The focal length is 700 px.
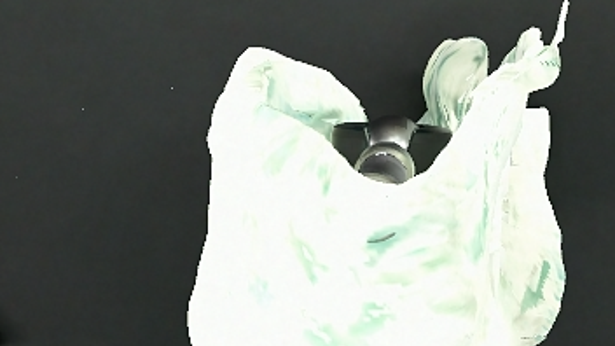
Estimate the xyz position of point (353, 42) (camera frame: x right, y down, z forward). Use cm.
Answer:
(2.1, -5.6, 30.9)

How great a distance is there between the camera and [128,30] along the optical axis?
0.318 m

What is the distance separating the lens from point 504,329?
0.670 ft

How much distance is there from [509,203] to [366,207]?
0.147m

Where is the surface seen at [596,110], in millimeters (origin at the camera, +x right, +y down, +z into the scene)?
(132, -28, 310)

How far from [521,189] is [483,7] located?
81 mm

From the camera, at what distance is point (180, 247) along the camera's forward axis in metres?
0.370

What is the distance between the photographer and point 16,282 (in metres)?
0.392

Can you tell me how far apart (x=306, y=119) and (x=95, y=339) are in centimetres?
24.7

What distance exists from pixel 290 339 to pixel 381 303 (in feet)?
0.085

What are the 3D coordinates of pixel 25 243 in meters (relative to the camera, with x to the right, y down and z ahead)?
(-0.144, 0.038, 0.379)

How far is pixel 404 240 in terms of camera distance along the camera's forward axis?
0.435ft

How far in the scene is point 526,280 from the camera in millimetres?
224

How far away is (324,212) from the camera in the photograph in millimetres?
134

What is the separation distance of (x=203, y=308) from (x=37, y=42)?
0.564 ft

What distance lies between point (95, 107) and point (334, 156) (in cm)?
22.5

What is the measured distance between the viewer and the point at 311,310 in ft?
0.485

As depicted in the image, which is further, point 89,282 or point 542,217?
point 89,282

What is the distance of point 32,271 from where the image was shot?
0.387m
